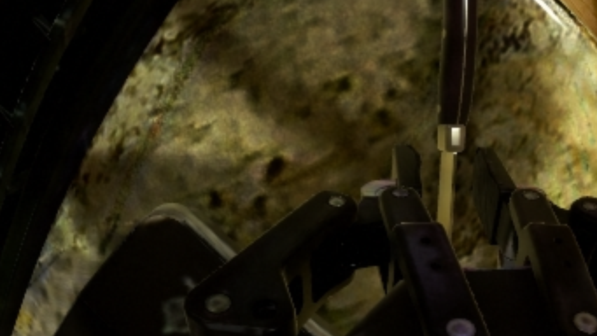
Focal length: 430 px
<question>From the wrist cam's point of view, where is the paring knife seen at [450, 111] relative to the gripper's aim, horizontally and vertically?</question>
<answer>Right by 0.4 cm; up by 1.9 cm</answer>
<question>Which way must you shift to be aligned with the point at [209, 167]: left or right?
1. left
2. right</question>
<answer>1</answer>
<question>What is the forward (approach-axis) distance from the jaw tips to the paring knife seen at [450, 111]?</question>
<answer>1.4 cm</answer>
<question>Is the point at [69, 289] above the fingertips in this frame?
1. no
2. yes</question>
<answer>1</answer>
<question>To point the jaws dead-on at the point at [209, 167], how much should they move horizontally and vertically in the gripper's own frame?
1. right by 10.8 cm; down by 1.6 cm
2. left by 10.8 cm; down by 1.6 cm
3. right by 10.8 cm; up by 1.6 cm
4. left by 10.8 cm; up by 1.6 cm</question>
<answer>2</answer>
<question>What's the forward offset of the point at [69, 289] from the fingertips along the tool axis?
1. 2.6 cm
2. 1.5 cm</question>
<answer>2</answer>
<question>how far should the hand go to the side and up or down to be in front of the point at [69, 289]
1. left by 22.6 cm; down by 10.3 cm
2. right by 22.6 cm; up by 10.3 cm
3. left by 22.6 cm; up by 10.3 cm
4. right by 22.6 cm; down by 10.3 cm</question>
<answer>1</answer>
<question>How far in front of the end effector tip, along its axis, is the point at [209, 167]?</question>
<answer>2.9 cm</answer>
